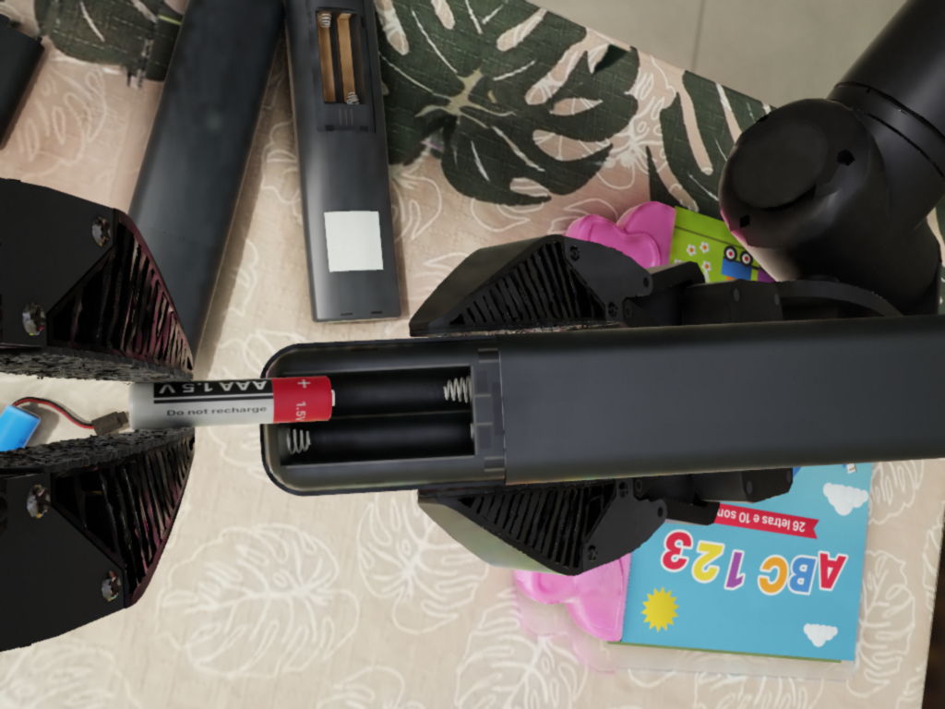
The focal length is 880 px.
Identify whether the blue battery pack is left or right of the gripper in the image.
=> Relative to the gripper, the blue battery pack is on the left.
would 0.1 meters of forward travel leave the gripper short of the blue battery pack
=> yep
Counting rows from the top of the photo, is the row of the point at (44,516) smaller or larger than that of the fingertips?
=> The row number is larger for the point at (44,516).
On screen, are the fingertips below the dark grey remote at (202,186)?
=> Yep.
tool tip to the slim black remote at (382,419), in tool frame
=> The TCP reaches the slim black remote at (382,419) after a tool-frame translation of 0.040 meters to the right, 0.004 meters down and 0.034 meters forward.
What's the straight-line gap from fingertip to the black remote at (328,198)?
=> The gap between the jaw tips and the black remote at (328,198) is about 0.264 meters.
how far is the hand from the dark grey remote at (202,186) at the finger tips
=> From the end effector fingertips to the dark grey remote at (202,186) it is 0.246 meters.
